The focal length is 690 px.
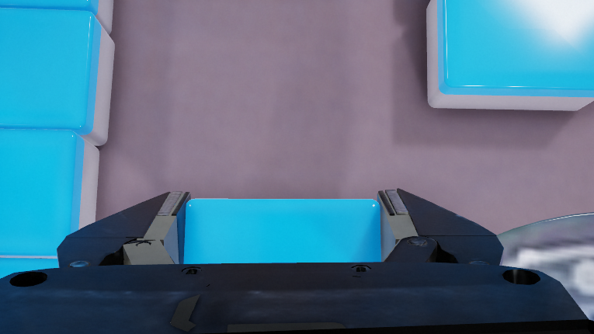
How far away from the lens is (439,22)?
21.2cm

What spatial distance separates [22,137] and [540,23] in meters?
0.156

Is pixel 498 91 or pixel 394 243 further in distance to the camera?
pixel 498 91

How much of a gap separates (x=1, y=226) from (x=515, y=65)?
15.5 centimetres

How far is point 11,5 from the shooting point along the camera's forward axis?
0.680 ft

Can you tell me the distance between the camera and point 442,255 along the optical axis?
0.481 feet

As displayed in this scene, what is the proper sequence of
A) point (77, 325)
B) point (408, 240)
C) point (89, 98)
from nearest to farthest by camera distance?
point (77, 325) < point (408, 240) < point (89, 98)

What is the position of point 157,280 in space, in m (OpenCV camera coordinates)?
(-0.020, 0.016, 0.099)

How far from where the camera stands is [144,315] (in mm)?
89

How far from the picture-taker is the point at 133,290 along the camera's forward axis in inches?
3.78

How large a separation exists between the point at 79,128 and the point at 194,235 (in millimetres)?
52

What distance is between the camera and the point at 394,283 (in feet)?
0.317

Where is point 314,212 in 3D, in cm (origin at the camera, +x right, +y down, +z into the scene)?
(0.4, 1.2, 18.0)

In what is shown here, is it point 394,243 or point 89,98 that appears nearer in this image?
point 394,243

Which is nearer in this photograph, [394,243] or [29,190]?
[394,243]

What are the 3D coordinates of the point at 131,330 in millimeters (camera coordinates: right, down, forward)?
(-20, 20, 85)

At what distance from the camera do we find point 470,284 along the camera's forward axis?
95mm

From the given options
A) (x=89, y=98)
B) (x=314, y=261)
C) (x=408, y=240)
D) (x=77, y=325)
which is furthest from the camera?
(x=89, y=98)

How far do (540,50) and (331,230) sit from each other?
0.085 meters

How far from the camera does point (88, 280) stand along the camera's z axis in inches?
3.88

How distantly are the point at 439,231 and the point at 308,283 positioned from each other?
66mm

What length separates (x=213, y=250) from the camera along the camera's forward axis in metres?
0.178
